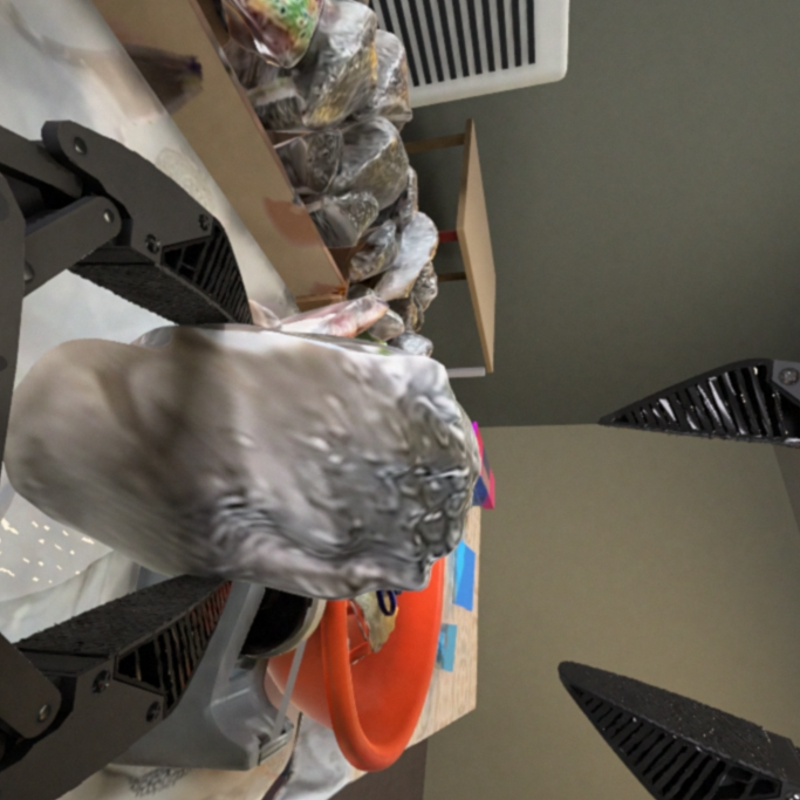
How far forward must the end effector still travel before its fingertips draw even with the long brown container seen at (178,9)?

Approx. 65 mm.

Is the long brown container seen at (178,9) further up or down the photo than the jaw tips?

Up.

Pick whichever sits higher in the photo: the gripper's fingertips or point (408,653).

The gripper's fingertips.

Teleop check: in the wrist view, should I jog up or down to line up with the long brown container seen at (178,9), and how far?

293 mm up.

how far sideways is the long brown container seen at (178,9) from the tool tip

97 mm left.

